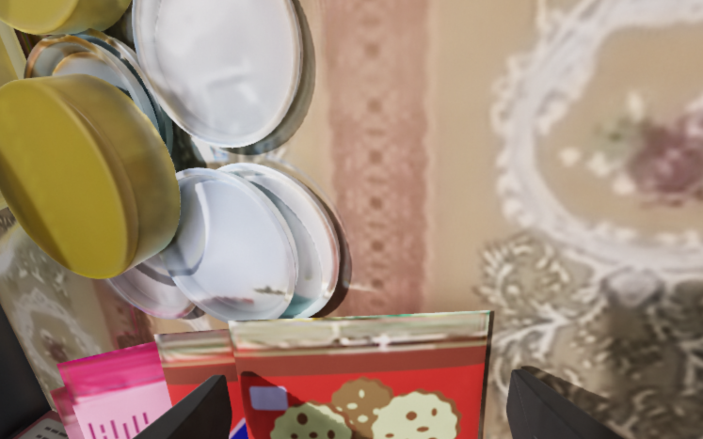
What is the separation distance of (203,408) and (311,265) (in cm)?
4.8

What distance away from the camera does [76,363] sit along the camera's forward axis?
124mm

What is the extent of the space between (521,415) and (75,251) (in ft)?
0.416

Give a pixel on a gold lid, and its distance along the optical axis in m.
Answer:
(99, 178), 0.108 m

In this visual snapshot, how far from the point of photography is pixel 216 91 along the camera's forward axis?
116mm

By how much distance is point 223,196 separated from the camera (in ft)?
0.395

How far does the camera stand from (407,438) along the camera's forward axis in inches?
4.57

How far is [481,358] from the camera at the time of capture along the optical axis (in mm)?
110

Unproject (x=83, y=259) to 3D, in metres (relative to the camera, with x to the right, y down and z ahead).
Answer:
(-0.078, 0.012, 0.125)

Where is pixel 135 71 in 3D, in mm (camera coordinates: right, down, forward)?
(-62, -43, 124)

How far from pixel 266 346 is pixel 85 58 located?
0.095 m

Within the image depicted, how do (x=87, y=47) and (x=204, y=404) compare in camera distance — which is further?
(x=87, y=47)

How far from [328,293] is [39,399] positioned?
0.225 m

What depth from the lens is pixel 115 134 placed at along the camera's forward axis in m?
0.105

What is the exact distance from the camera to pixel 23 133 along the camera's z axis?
4.46 inches

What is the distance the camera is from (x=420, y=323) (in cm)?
10.6

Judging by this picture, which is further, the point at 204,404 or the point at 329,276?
the point at 329,276

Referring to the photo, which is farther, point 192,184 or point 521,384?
point 192,184
